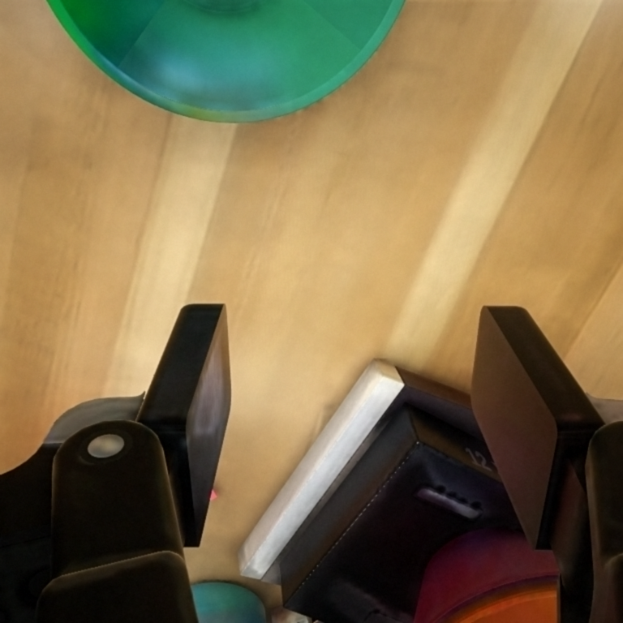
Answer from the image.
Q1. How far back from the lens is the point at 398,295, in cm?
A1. 32.7 cm

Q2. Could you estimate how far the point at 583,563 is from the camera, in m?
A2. 0.078 m

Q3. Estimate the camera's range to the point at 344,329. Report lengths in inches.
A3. 13.1 in

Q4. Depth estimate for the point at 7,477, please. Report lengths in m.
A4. 0.077 m

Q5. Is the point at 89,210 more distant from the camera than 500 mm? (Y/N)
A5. N

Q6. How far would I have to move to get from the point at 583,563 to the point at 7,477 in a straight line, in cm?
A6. 6.9 cm

